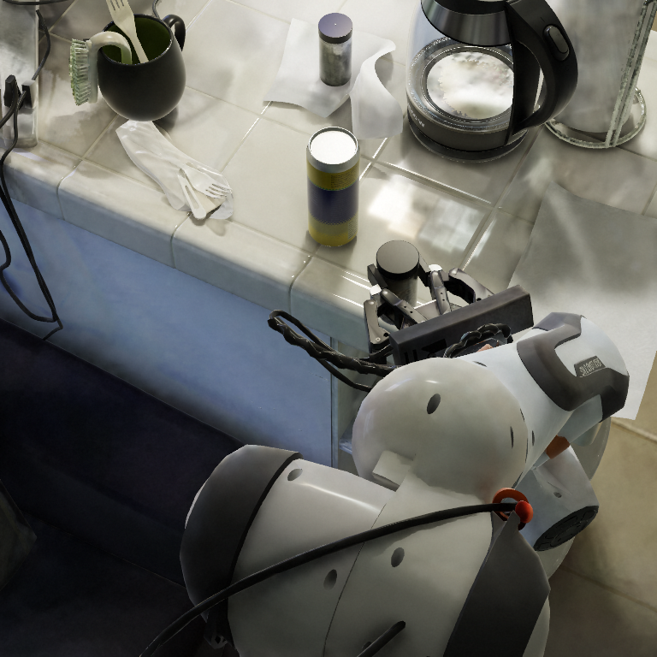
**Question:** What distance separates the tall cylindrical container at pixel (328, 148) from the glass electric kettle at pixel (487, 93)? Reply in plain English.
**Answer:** Close to 0.7 ft.

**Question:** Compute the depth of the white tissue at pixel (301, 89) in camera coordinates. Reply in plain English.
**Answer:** It's roughly 5.5 ft from the lens.

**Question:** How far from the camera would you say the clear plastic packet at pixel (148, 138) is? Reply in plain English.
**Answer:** The camera is 5.3 ft from the clear plastic packet at pixel (148, 138).

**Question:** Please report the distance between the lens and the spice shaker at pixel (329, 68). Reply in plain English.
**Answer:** Approximately 5.4 ft.

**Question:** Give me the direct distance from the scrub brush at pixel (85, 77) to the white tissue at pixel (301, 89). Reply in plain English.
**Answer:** approx 0.9 ft

